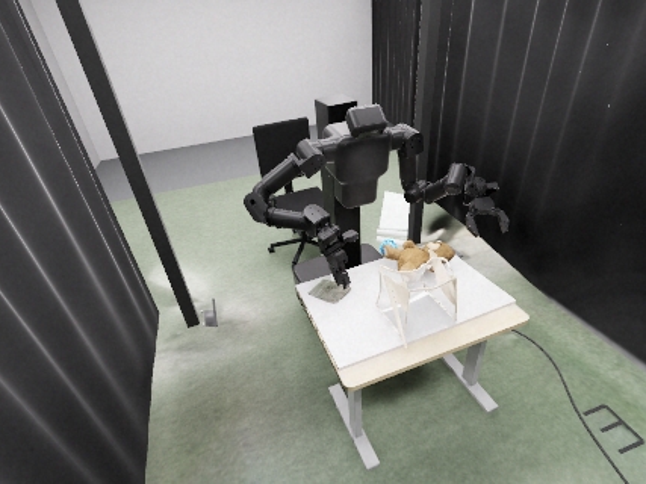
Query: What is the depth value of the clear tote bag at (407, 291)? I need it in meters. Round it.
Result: 1.3 m
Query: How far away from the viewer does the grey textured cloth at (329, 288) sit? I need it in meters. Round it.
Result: 1.7 m
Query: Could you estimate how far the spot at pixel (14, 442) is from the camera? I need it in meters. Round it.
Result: 0.8 m
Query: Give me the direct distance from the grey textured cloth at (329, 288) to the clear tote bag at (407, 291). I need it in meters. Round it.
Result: 0.4 m
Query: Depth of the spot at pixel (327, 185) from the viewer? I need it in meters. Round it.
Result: 1.9 m
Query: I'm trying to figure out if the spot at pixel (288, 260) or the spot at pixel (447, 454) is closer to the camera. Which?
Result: The spot at pixel (447, 454)
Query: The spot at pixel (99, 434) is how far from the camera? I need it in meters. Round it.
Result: 1.1 m
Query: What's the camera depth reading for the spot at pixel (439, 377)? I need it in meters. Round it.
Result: 1.9 m
